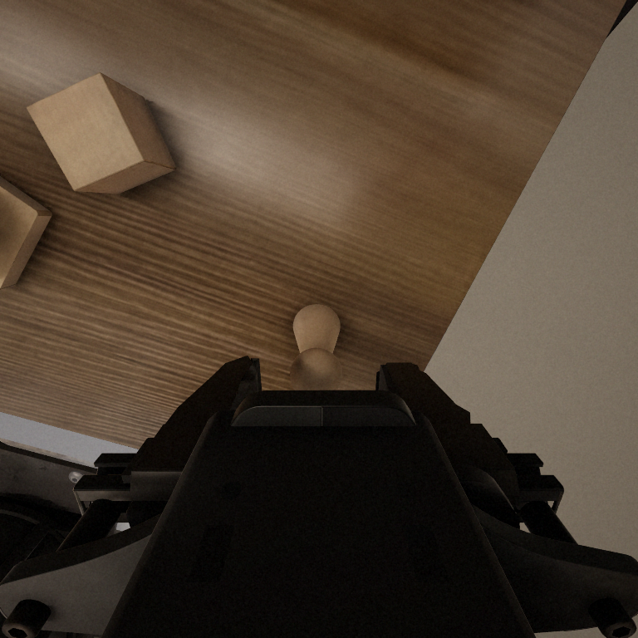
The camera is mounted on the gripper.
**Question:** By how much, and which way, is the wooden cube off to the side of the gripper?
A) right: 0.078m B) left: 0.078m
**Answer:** B) left: 0.078m

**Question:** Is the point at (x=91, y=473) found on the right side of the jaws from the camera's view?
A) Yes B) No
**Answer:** B) No

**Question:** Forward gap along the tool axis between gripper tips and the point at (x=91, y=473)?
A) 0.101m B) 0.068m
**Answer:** B) 0.068m

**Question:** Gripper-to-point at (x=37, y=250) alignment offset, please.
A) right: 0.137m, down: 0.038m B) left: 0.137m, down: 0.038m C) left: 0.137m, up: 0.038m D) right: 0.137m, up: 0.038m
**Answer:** C) left: 0.137m, up: 0.038m

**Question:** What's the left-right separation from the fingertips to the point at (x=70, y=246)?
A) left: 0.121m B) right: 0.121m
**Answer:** A) left: 0.121m

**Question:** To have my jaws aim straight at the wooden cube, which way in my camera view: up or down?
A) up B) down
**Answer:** A) up

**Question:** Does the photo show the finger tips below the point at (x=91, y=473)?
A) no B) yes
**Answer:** A) no

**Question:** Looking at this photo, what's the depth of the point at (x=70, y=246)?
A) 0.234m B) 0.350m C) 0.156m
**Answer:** C) 0.156m

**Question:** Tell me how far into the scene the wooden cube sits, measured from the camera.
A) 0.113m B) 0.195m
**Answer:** A) 0.113m

